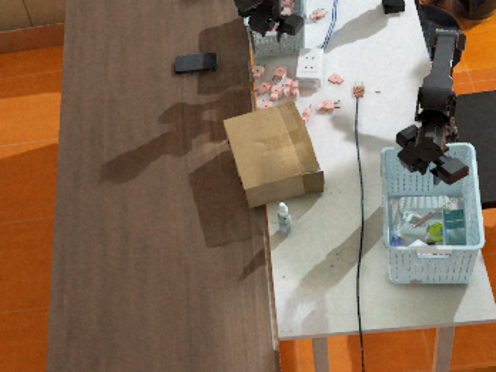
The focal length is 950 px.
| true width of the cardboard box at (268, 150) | 0.20 m. |
